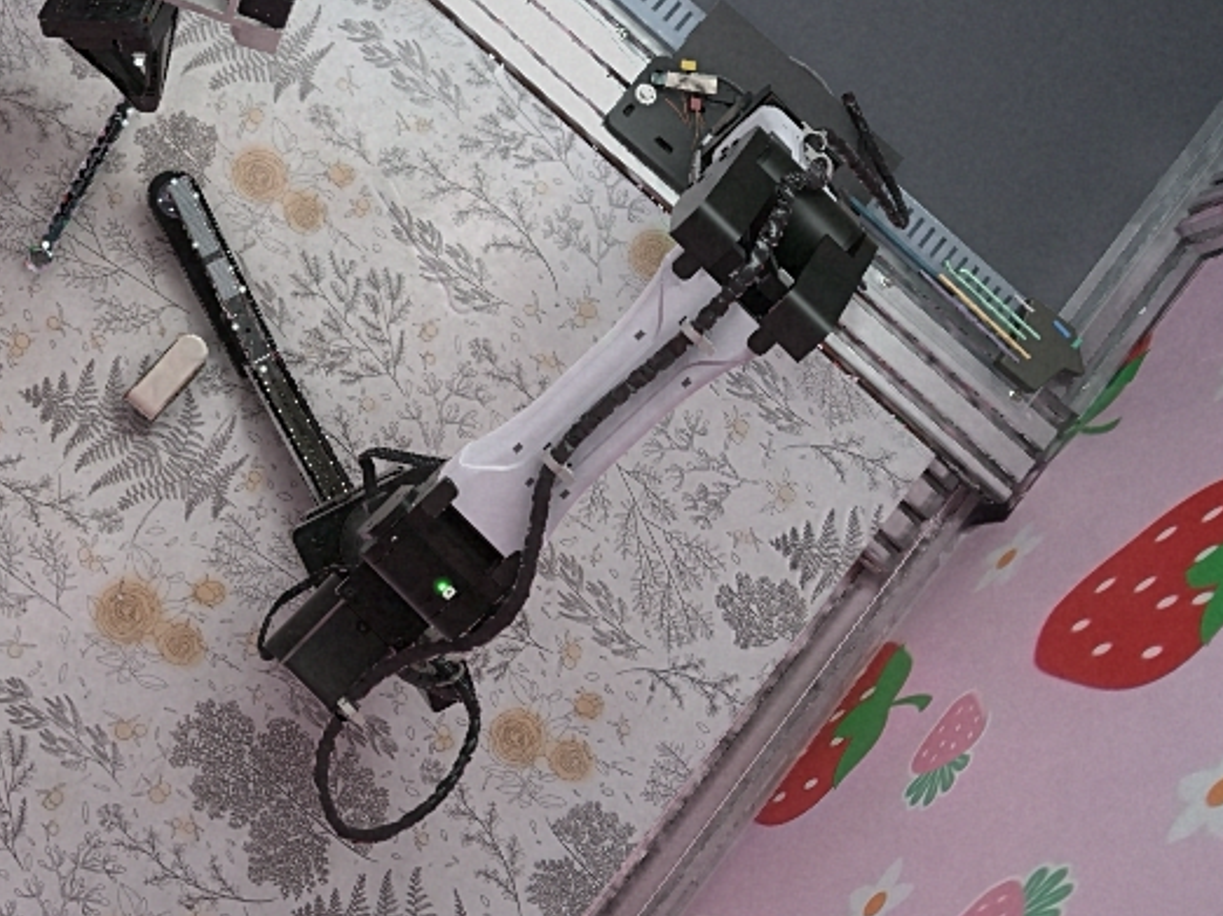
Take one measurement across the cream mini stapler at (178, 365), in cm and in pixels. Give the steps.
Actual size ≈ 6.3 cm
Edges: (138, 409), (202, 340)
Size in pixels = √((202 - 138)² + (409 - 340)²) = 94 px
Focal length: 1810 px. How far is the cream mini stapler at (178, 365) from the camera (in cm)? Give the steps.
Depth = focal length × actual size / size in pixels = 1810 × 6.3 / 94 = 121.3 cm
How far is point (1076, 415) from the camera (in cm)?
135.0
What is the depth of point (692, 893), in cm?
130.0
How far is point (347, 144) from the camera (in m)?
1.29
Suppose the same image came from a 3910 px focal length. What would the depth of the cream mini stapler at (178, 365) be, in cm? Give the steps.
Depth = focal length × actual size / size in pixels = 3910 × 6.3 / 94 = 262.1 cm
